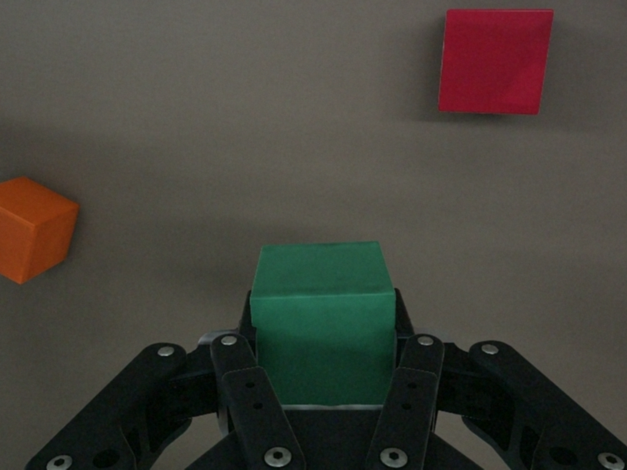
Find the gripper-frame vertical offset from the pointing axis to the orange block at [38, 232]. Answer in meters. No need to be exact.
down: 0.02 m

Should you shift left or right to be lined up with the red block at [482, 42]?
right

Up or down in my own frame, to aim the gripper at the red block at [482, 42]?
up

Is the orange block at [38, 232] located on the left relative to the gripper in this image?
yes

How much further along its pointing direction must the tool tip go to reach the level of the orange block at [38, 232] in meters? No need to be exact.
0.15 m

